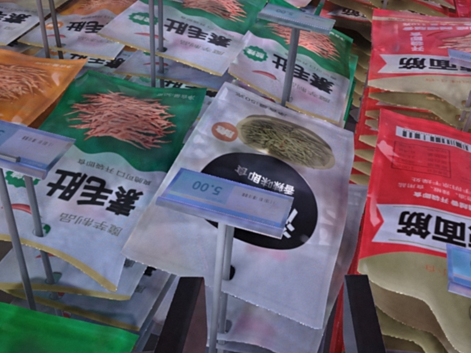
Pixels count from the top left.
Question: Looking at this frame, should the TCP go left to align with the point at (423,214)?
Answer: No

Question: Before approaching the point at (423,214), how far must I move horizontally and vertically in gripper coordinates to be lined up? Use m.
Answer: Right by 0.118 meters, then down by 0.109 meters

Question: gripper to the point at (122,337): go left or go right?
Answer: Left

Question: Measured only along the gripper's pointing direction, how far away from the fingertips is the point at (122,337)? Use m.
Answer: 0.213 meters

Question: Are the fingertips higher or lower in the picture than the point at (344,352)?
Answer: Higher

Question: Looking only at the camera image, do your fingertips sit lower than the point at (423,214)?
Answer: Yes

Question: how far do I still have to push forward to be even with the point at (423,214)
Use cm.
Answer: 28.5 centimeters

